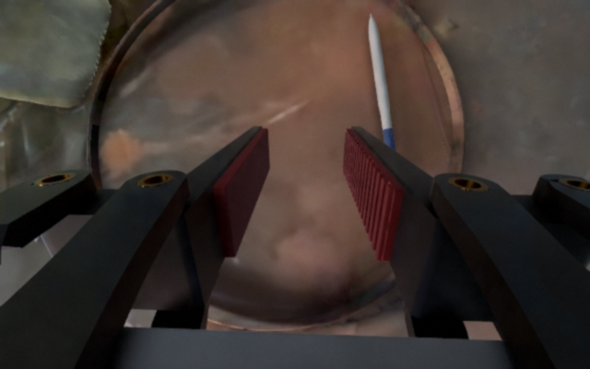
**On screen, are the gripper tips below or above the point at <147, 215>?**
above

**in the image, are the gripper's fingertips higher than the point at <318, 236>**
yes

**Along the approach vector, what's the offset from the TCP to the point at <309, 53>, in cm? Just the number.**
10.7

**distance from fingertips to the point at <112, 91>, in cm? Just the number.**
19.5

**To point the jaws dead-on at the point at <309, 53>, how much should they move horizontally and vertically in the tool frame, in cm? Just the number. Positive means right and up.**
(0.2, 5.1)

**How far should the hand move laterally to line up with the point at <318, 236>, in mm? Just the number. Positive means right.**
11

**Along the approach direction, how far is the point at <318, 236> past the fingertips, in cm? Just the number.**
3.5

